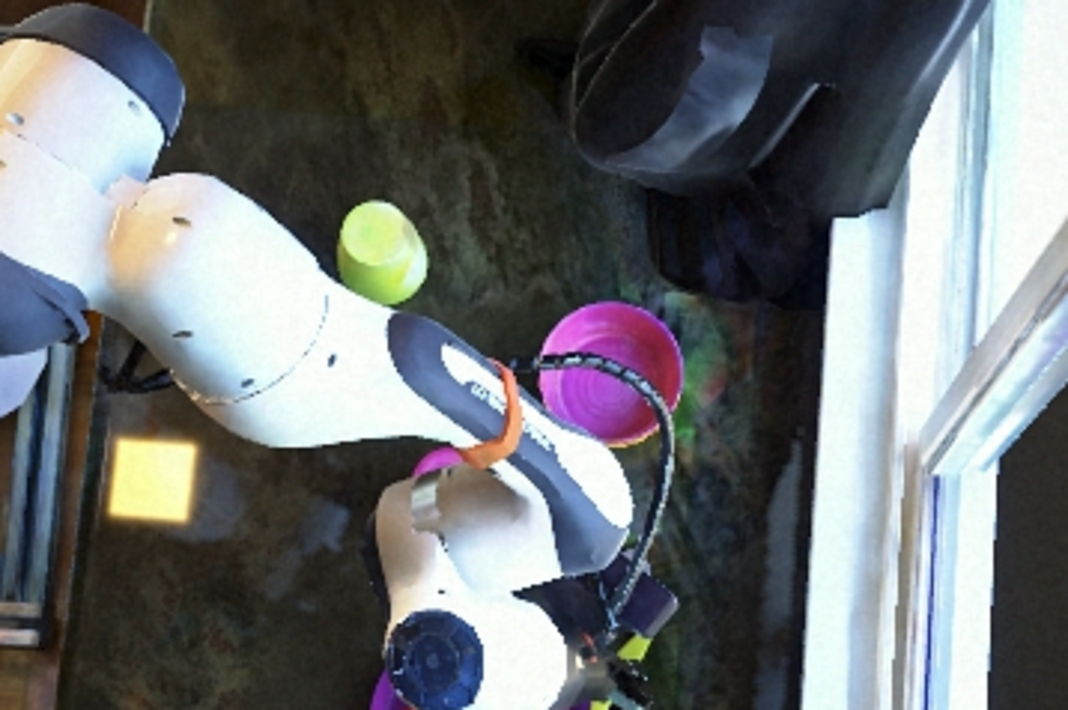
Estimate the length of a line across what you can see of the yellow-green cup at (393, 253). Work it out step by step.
Physical span ≈ 7.7 cm
Edge pixels: (337, 253), (426, 253)
Apparent span = 426 − 337 = 89 px
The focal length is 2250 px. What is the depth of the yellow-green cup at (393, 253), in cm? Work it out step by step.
Depth = focal length × physical span ÷ apparent span = 2250 × 7.7 ÷ 89 = 194.7 cm
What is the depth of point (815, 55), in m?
1.56
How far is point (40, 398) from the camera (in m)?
1.92
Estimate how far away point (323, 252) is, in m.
1.93
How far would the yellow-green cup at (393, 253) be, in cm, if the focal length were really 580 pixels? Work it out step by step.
Depth = focal length × physical span ÷ apparent span = 580 × 7.7 ÷ 89 = 50.2 cm
